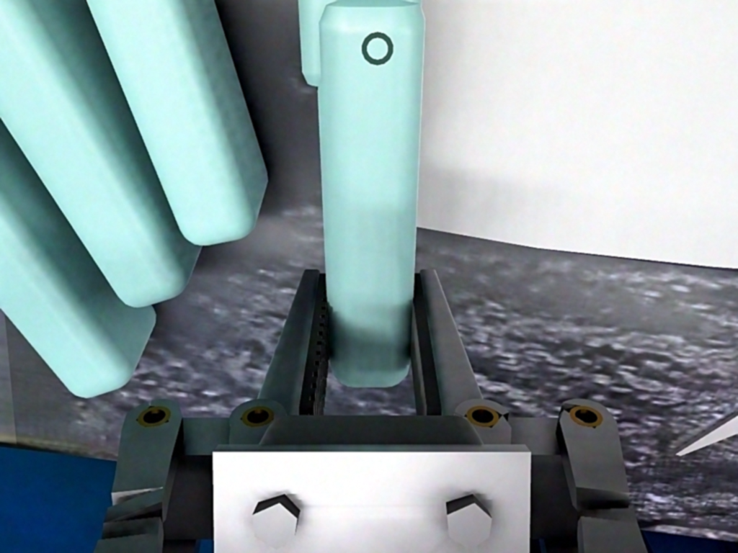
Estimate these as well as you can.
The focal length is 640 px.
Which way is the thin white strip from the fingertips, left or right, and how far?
0.151 metres right
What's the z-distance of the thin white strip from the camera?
0.273 metres
